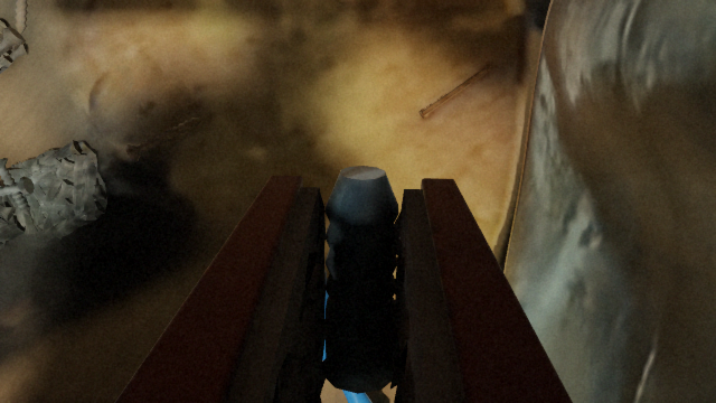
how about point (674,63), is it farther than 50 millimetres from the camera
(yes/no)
Yes
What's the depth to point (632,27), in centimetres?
12.0 centimetres from the camera.
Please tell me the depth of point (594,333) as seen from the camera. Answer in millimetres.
Somewhere near 166 millimetres.
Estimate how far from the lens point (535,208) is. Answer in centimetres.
Its depth is about 19.7 centimetres.
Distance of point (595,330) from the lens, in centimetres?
16.6 centimetres.
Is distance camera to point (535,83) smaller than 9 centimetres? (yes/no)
No
